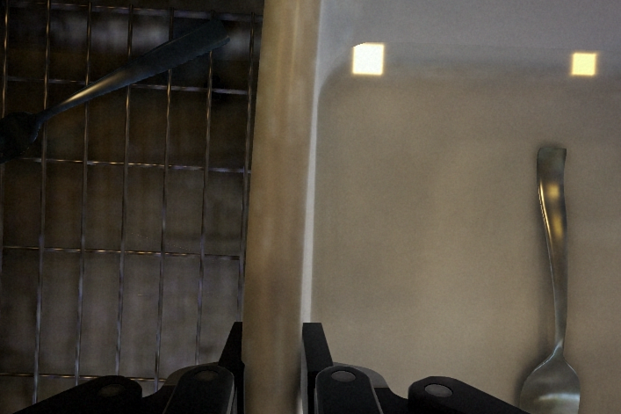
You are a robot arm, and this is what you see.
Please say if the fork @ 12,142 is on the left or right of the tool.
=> Left.
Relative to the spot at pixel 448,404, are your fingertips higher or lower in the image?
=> In the image, the fingertips appear higher than the spot at pixel 448,404.
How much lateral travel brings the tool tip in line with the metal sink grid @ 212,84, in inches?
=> About 1.8in to the left, I think.
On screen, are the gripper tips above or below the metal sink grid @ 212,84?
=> In the image, the gripper tips are below the metal sink grid @ 212,84.
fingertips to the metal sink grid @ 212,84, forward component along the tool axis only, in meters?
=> The metal sink grid @ 212,84: 0.148m.
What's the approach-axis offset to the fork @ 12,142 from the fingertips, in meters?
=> About 0.139m along the axis.
